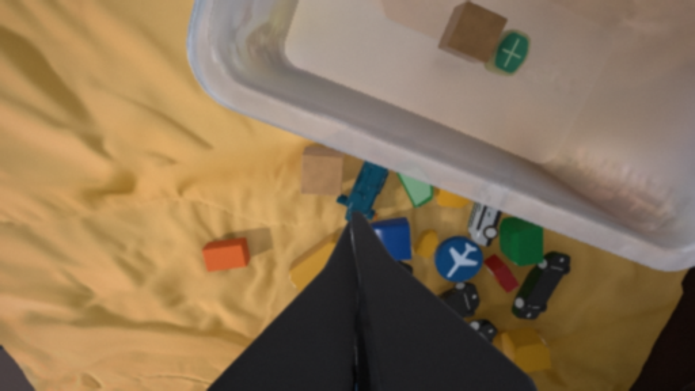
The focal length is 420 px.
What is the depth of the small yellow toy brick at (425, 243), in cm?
33.6
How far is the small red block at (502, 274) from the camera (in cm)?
33.6
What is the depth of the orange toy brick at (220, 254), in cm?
32.9
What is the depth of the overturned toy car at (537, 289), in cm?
36.1
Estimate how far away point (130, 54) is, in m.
0.301
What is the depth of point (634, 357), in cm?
39.4
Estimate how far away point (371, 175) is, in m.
0.313
